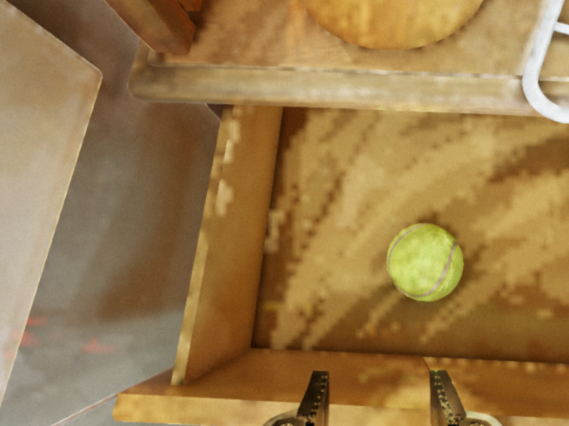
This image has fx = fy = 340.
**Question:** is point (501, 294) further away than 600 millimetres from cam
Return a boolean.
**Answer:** false

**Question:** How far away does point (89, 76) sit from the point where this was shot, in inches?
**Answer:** approximately 8.9 inches

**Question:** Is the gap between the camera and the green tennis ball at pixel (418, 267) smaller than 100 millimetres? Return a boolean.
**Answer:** false

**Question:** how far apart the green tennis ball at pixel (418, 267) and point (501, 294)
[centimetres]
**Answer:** approximately 10.3 centimetres

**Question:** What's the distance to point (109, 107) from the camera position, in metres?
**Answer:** approximately 0.256 metres

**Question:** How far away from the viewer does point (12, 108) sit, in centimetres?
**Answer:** approximately 19.1 centimetres

